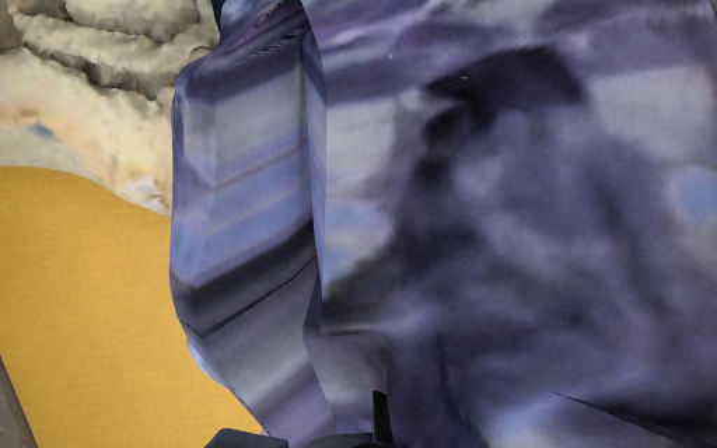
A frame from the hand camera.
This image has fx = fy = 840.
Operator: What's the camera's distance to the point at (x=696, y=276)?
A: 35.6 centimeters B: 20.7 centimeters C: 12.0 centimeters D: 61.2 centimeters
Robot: C
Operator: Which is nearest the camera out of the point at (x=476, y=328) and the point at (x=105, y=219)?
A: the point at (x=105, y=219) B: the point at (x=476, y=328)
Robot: B
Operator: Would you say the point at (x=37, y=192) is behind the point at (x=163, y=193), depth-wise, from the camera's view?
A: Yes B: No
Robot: A
